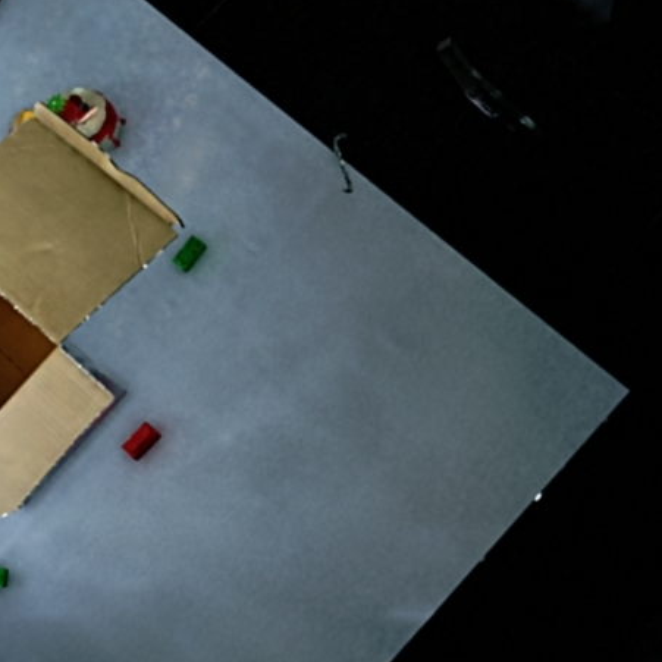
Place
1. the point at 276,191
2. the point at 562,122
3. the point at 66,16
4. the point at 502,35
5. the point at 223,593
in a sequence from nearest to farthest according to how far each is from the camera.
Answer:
the point at 223,593 → the point at 276,191 → the point at 66,16 → the point at 562,122 → the point at 502,35

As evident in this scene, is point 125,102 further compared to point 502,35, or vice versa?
point 502,35

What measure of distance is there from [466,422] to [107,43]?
53.2 cm

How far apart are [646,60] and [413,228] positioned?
2.696ft

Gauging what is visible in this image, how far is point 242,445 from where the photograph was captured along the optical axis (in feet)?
3.353

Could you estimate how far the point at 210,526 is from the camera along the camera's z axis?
1006mm

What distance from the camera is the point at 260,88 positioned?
169.7cm

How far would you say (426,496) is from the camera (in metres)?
0.987

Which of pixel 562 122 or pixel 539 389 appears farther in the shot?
pixel 562 122

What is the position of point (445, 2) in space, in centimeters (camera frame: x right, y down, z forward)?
(17.2, -49.4, 169.5)

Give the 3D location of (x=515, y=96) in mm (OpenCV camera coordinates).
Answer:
(217, -275, 1320)

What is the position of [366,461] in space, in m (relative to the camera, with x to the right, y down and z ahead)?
(0.031, 0.115, 1.003)

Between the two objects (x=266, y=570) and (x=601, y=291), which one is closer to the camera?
(x=266, y=570)

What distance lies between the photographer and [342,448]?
3.310 ft

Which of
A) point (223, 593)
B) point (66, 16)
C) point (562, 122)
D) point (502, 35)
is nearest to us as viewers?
point (223, 593)

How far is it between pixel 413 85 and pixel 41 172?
0.827m

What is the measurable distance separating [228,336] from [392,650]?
1.041 feet

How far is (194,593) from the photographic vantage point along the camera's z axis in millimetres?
991

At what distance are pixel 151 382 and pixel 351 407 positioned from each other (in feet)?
0.614

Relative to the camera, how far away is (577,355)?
1003mm

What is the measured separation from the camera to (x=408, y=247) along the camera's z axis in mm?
1053

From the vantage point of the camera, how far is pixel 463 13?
5.531 feet

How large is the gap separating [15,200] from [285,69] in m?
0.830
